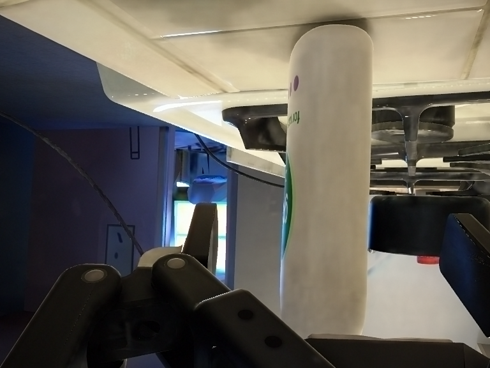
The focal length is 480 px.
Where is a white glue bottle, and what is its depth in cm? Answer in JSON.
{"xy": [336, 68], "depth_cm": 14.7}
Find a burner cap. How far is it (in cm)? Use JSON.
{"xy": [443, 131], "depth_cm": 36.2}
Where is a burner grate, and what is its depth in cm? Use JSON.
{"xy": [412, 109], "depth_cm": 27.1}
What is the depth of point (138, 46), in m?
0.184
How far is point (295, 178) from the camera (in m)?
0.154
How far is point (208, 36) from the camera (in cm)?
17.3
